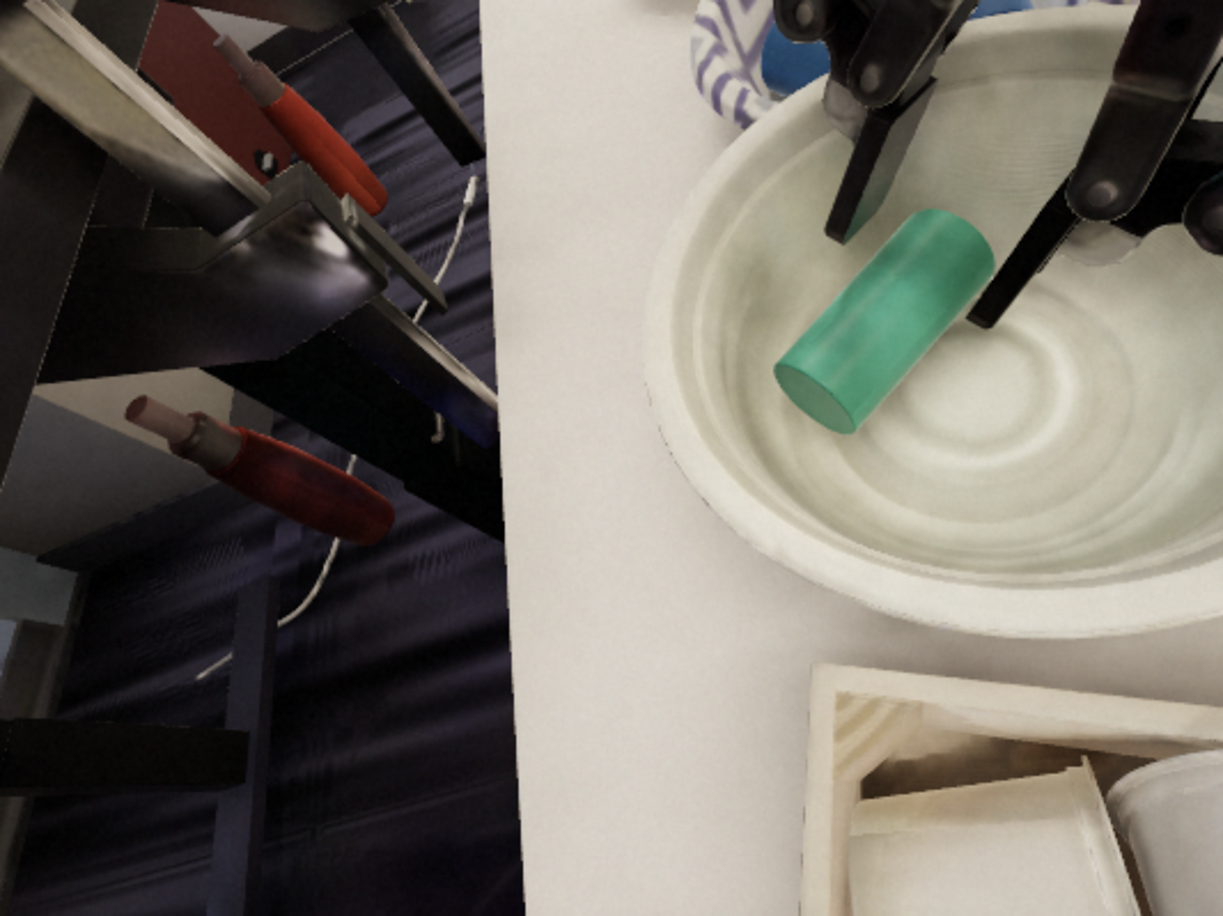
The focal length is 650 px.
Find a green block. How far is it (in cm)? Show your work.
Location: (877, 301)
Edge pixels: (803, 411), (970, 223)
Apparent size = sqrt((970 - 803)^2 + (411 - 223)^2) = 251 px
Actual size: about 6.5 cm
Depth = focal length * actual size / apparent size = 650 * 6.5 / 251 = 16.8 cm
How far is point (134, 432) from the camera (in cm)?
120.6
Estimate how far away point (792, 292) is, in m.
0.200
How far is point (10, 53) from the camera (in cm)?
12.8
